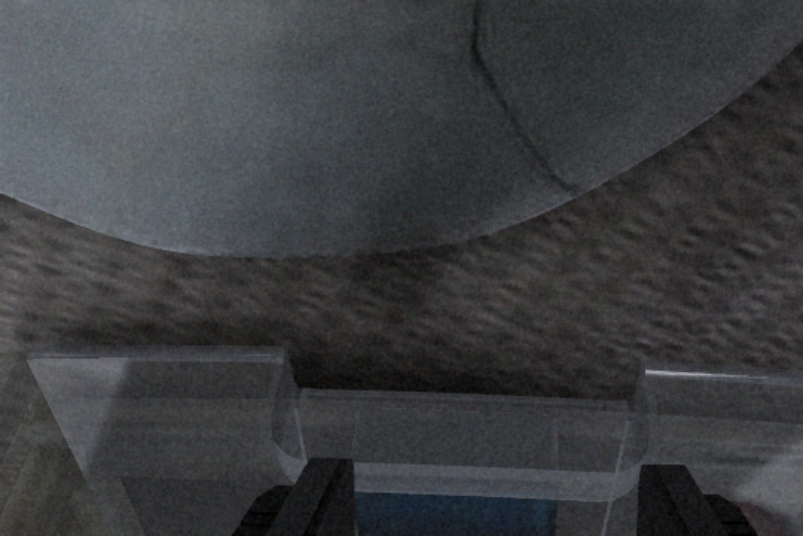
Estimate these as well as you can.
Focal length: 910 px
Question: Give the horizontal offset in the image from the fingertips to pixel [51, 96]. Use inches. Reply in plain English.
Answer: To line the gripper up with pixel [51, 96], it needs to move 3 inches left.

Question: Should the end effector go left or right so it's aligned with pixel [408, 234]? Reply in plain English.
Answer: To reach pixel [408, 234], the hand has to go left.

Question: Up or down from the gripper's aim in the wrist cam: how far to pixel [51, 96]? Use inches. Reply in plain English.
Answer: Aligning the fingers with pixel [51, 96], as seen in the wrist camera, takes a vertical move of 3 inches up.

